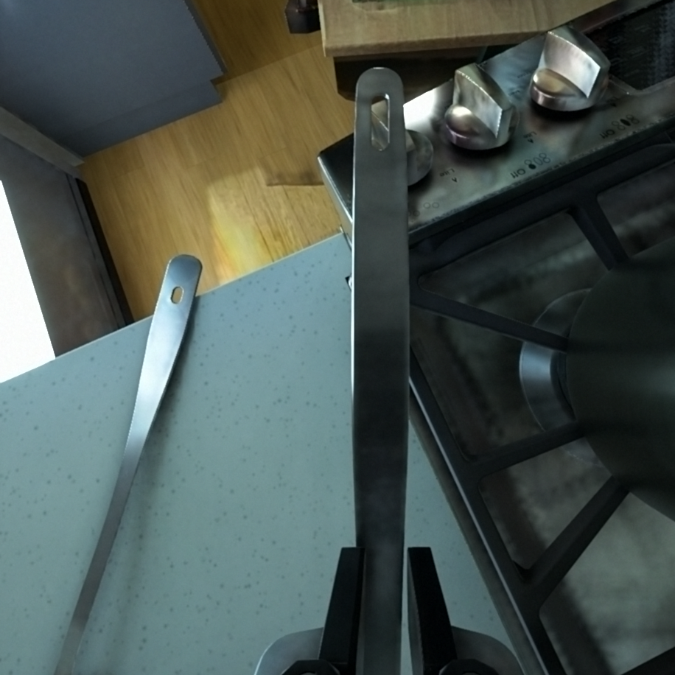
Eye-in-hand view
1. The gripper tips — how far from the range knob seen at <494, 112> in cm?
24.7 cm
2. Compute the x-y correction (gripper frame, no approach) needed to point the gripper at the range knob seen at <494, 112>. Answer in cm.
right 7.3 cm, up 21.6 cm
